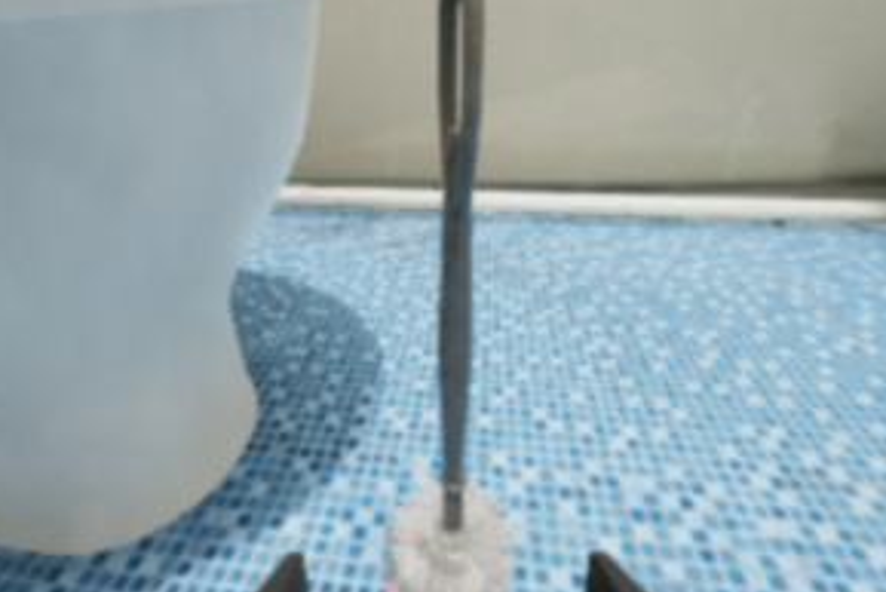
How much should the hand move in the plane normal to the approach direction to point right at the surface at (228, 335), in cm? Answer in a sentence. Shift 16.1cm left and 8.3cm down.
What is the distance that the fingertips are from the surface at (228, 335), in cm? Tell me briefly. Estimated at 32.3cm.
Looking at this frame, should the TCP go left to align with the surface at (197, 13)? Yes
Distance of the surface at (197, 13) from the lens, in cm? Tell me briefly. Estimated at 16.6cm.
